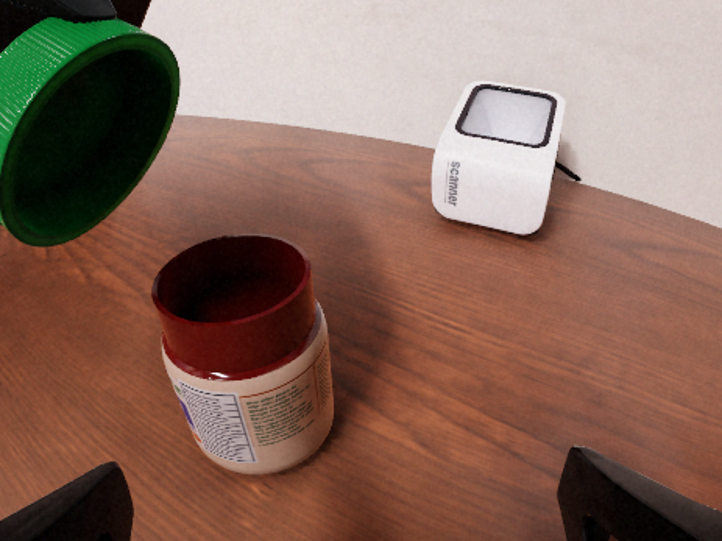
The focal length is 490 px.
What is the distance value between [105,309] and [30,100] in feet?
0.78

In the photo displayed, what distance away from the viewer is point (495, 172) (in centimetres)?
33.4

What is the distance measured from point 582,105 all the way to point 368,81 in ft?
0.76

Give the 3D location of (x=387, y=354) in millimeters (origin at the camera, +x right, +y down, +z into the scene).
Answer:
(14, 44, 255)

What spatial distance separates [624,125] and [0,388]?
20.88 inches

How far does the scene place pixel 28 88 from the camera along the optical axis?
8.6cm

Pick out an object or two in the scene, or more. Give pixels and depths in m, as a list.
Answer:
- open round container [267,348]: 0.158 m
- white barcode scanner [488,148]: 0.339 m

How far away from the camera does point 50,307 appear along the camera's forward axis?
295 millimetres

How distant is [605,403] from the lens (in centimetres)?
22.0

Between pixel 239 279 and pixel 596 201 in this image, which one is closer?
pixel 239 279

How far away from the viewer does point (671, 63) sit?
345 millimetres

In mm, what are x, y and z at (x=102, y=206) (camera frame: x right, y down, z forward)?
(-84, -22, 143)

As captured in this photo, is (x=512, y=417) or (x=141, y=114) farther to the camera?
(x=512, y=417)

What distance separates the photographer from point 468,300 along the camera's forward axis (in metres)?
0.29

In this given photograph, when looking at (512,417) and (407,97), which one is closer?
(512,417)

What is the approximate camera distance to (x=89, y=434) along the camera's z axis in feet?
0.68

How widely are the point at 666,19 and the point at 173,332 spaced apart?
1.453 ft

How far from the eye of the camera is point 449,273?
317 millimetres
